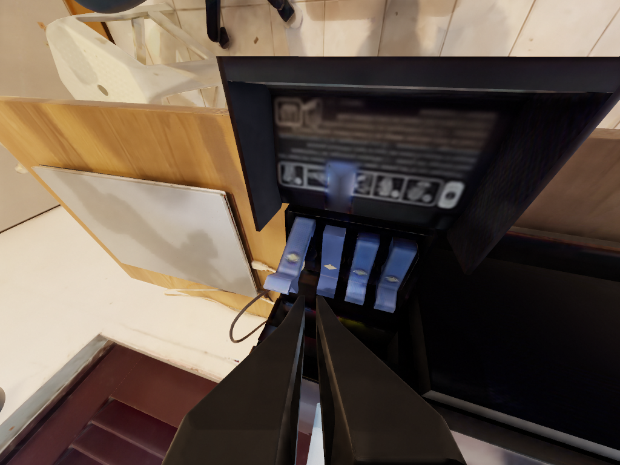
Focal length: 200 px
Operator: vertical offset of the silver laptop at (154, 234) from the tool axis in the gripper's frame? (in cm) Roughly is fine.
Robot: down: 6 cm
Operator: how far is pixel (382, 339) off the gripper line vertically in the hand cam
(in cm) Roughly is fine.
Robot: down: 4 cm
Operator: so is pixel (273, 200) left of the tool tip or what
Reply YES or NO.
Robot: YES
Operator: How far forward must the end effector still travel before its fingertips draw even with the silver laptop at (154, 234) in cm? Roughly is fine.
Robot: approx. 25 cm
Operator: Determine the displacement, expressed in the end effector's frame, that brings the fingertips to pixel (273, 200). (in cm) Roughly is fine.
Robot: left: 2 cm, then up: 6 cm, then forward: 1 cm
